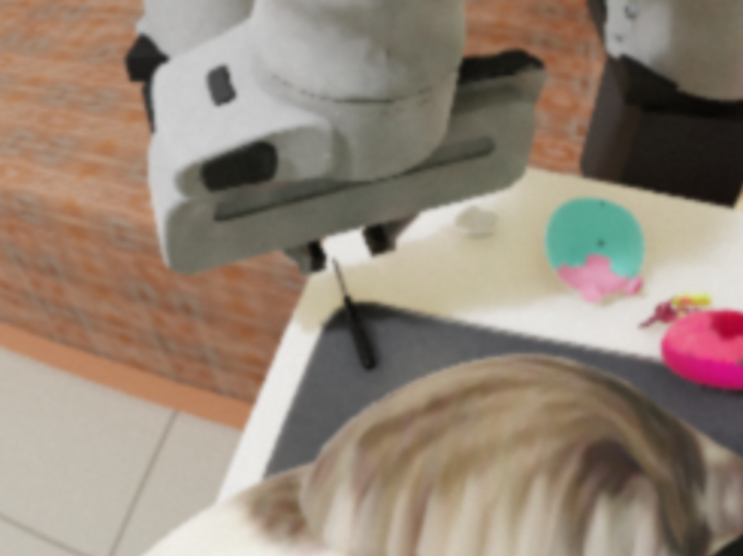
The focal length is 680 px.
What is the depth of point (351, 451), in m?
0.195
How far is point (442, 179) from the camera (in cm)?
34.9
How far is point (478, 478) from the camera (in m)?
0.176
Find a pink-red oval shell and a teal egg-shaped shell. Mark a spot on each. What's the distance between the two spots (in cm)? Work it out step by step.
Pink-red oval shell: at (708, 361), depth ≈ 35.7 cm
Teal egg-shaped shell: at (572, 225), depth ≈ 44.0 cm
Difference in the image plane ≈ 9.9 cm
Depth difference = 44.0 - 35.7 = 8.3 cm
Straight-line distance = √(difference in the image plane² + depth difference²) = √(9.9² + 8.3²) = 12.9 cm
